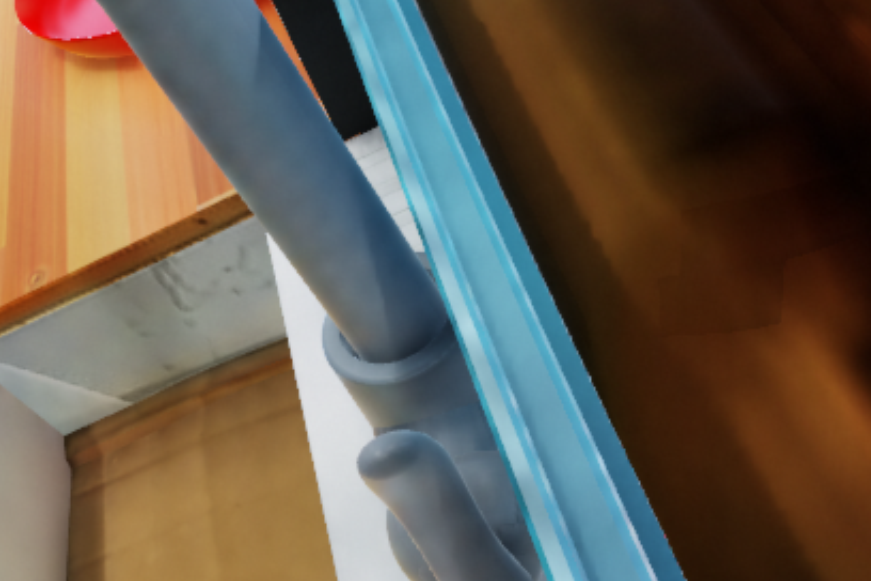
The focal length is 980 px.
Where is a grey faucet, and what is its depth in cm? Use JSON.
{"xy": [233, 50], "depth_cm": 14.8}
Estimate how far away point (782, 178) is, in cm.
11.9
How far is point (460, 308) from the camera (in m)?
0.082
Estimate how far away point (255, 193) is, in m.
0.169
